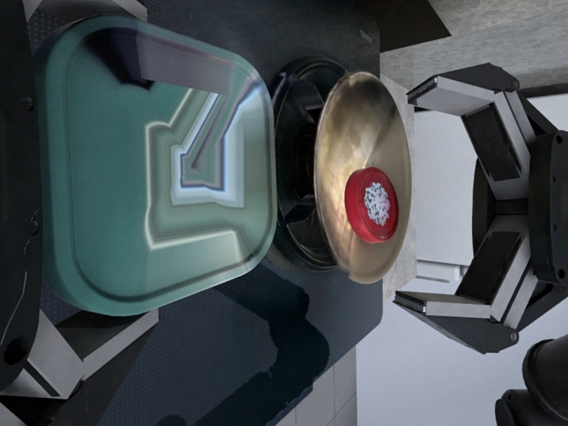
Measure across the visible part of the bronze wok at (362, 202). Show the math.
True size ≈ 20.3 cm
Edge pixels: (362, 70), (362, 283)
Size in the image = 283 - 70 = 213 px
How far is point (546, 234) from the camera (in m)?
0.168
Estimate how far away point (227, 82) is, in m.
0.147
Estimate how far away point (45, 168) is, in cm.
9.3
